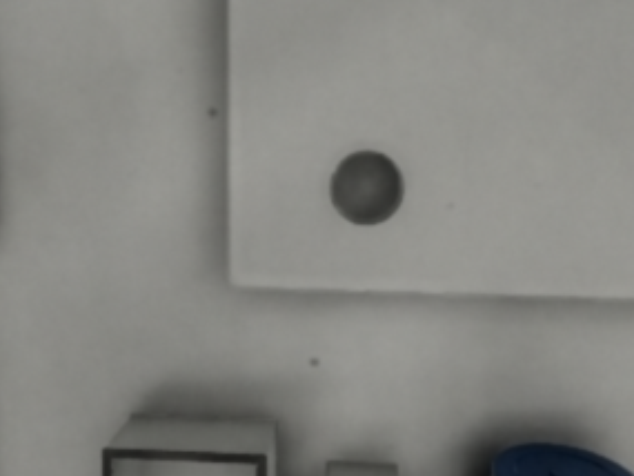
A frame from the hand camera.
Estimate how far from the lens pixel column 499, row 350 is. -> 16.0 cm
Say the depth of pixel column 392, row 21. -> 13.8 cm
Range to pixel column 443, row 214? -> 14.3 cm
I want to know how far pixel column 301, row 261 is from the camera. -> 14.6 cm
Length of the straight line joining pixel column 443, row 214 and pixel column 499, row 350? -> 4.2 cm
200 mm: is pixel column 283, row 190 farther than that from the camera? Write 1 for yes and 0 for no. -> 0
